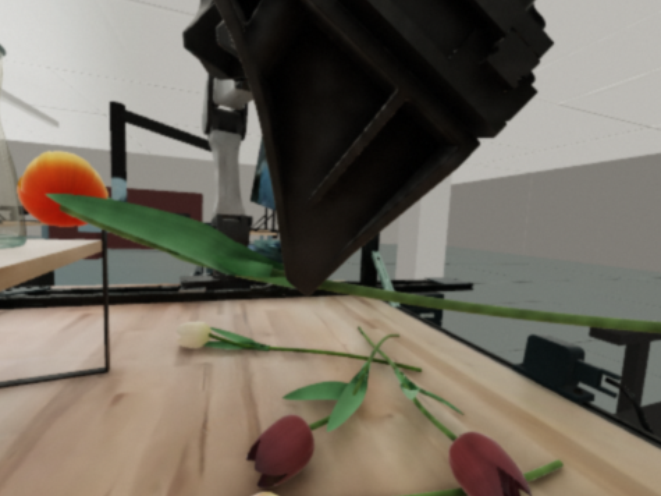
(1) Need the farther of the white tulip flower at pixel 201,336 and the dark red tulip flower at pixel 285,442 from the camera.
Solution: The white tulip flower is further.
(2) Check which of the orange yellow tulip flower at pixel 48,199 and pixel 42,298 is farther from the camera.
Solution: The farther one is pixel 42,298.
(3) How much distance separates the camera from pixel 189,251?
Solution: I'd estimate 106 millimeters.
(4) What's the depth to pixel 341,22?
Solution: Maybe 68 millimeters.
